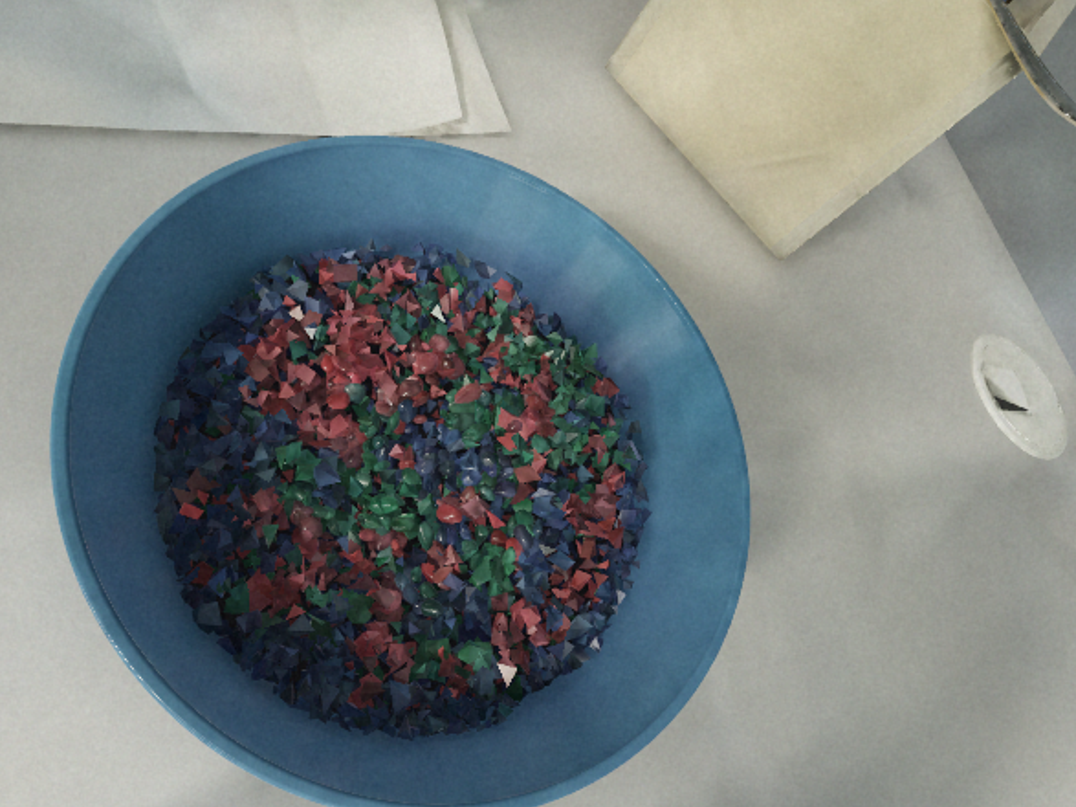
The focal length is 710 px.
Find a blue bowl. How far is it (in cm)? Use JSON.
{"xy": [182, 666], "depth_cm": 13.9}
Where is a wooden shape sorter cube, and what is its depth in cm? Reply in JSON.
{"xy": [805, 96], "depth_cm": 32.6}
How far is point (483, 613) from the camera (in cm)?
20.1
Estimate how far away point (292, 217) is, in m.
0.20
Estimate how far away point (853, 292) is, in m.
0.40
